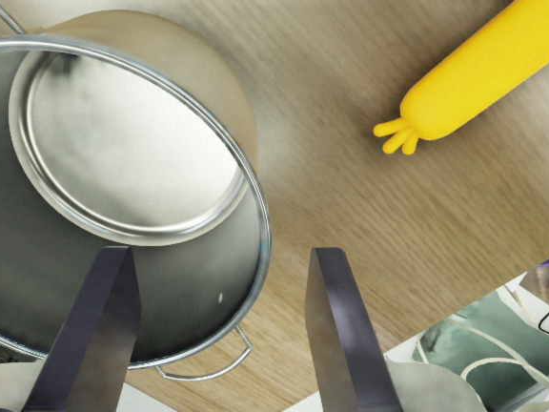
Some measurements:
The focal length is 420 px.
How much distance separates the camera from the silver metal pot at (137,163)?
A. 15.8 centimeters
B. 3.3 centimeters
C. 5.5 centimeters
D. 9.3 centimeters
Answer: A
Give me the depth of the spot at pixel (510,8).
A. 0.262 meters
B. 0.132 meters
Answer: B
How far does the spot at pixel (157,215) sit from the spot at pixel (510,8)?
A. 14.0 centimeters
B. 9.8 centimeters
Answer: A
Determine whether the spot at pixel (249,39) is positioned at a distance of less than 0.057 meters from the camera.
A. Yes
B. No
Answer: B
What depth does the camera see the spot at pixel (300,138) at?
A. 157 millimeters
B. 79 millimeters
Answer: A
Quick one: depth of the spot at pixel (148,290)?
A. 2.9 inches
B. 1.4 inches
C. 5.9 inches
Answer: C
